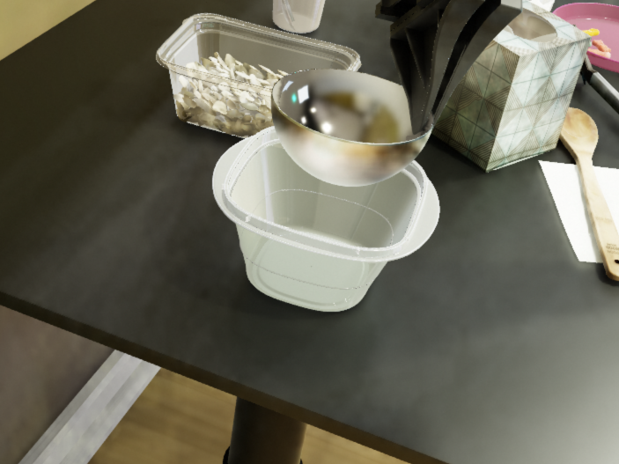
<question>How far is the wooden spoon located at (576,131) from the shiny silver container located at (334,108)? Give it in centimetres. No need to be exact.</question>
<answer>39</answer>
<question>farther from camera: the shiny silver container located at (334,108) than the wooden spoon located at (576,131)?</question>
<answer>No</answer>
<question>What distance separates point (62,119) from the camera? Give it in centimetres. No need to be exact.</question>
<answer>94</answer>
<question>Estimate the camera's range to point (57,21). Give it in centimetres. No need to be exact.</question>
<answer>111</answer>
<question>Estimate the distance from the camera to point (103,242). Give it in centimetres. No need to be exact.</question>
<answer>80</answer>
<question>Point (604,460) is how far from the camera? Give it in centimetres. No need to be exact.</question>
<answer>68</answer>
<question>Roughly how far is point (62,119) from point (57,21) in the actual scene? Give it in centimetres. No need to be exact.</question>
<answer>22</answer>
